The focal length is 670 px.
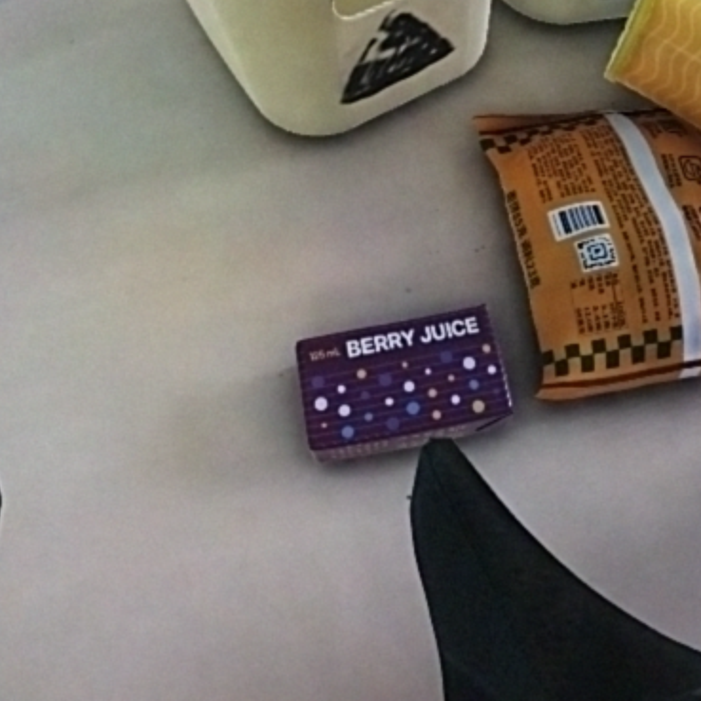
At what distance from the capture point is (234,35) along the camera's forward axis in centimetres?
29.7

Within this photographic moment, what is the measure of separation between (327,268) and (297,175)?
6.2 cm

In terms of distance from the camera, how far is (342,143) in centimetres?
36.8

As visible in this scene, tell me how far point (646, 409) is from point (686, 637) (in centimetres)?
10.9

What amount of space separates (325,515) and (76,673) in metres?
0.141

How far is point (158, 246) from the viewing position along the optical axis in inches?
13.95

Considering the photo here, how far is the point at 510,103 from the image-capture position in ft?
1.207

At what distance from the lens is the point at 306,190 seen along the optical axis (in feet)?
1.177

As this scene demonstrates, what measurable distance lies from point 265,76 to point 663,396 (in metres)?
0.256

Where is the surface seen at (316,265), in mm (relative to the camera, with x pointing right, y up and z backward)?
(-18, 44, -342)

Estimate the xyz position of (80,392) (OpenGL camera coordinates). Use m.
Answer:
(-0.138, -0.025, -0.327)

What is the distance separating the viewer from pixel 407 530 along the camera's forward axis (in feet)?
0.960

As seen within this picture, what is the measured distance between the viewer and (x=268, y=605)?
28.5 cm

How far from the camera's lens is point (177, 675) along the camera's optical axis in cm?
27.5

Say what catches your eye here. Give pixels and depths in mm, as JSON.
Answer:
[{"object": "purple juice box", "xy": [342, 380], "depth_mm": 286}, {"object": "orange snack bag", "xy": [652, 306], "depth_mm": 283}]
